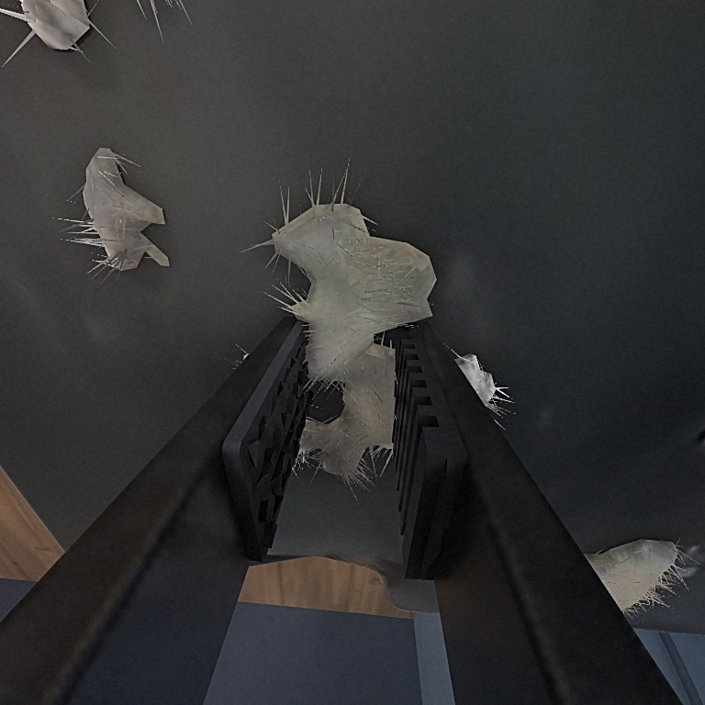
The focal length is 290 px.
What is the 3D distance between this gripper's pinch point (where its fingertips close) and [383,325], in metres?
0.015

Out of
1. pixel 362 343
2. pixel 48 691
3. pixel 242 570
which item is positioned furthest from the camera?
pixel 362 343

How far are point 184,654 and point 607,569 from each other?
0.144 m

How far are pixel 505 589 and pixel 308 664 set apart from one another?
6.509 feet

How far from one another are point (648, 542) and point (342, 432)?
121 mm

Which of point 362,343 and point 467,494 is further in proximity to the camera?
point 362,343

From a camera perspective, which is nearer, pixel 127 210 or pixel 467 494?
pixel 467 494

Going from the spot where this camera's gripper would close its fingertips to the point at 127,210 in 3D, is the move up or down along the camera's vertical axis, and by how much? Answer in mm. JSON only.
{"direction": "up", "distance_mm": 31}

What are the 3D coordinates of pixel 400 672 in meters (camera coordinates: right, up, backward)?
(0.225, -1.492, -1.370)

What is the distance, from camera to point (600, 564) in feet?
0.353

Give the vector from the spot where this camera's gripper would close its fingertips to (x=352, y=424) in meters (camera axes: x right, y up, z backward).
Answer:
(-0.001, -0.014, -0.002)

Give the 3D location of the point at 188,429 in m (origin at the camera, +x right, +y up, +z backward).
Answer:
(-0.018, -0.009, -0.033)

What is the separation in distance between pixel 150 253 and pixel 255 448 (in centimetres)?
5.8

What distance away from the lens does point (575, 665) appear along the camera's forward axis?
1.6 cm

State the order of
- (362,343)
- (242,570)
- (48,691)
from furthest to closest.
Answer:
(362,343), (242,570), (48,691)

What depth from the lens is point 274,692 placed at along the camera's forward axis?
1.285 m

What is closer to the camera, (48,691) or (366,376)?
(48,691)

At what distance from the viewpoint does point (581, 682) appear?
0.016m

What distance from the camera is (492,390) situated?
0.224 ft

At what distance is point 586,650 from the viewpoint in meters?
0.017

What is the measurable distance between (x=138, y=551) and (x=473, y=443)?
0.031 m

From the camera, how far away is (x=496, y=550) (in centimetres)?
2.3

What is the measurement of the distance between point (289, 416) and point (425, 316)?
1.32 inches

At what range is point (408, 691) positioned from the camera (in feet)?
4.322

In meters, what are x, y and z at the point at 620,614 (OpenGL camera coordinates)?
(0.017, -0.017, -0.019)

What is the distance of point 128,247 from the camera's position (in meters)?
0.062
